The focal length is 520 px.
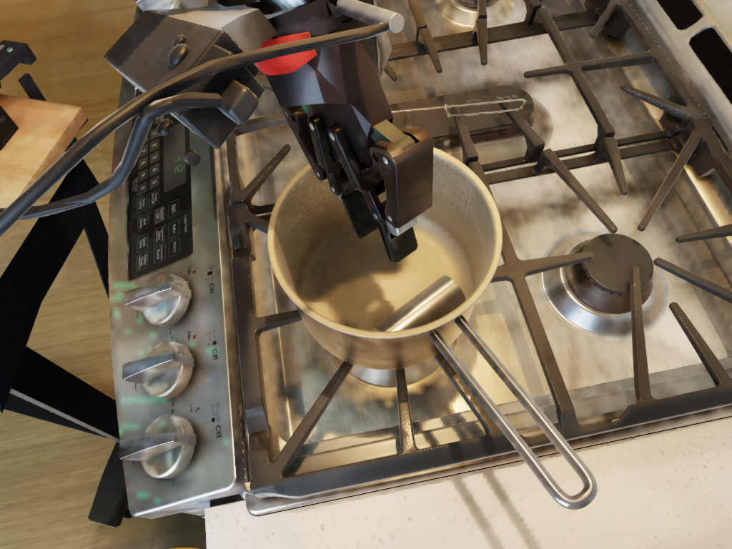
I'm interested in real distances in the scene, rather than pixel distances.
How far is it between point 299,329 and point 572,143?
0.405 metres

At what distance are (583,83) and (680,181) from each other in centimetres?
15.7

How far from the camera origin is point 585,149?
0.580 metres

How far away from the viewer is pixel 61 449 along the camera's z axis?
53.33 inches

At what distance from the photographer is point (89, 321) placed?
4.996 feet

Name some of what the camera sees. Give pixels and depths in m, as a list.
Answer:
- steel pot [457,237]: 0.477 m
- range knob [159,308]: 0.498 m

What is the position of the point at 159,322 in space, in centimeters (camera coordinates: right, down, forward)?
(-19.7, 4.6, 49.5)

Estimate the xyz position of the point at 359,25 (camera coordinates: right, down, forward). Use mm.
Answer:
(-3, -125, 262)

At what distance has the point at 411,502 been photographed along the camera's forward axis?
43.5 cm

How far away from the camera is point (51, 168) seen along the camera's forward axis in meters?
0.149

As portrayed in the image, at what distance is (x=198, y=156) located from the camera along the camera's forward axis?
18.9cm

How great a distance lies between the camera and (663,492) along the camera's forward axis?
43.1cm

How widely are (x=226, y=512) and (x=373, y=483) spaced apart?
126mm

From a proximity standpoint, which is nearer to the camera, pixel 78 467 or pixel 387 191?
pixel 387 191

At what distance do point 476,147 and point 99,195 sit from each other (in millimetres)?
516

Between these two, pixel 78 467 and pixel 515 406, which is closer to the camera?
pixel 515 406

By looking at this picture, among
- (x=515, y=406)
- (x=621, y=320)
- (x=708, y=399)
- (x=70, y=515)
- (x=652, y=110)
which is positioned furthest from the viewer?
(x=70, y=515)

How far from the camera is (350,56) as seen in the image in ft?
0.868
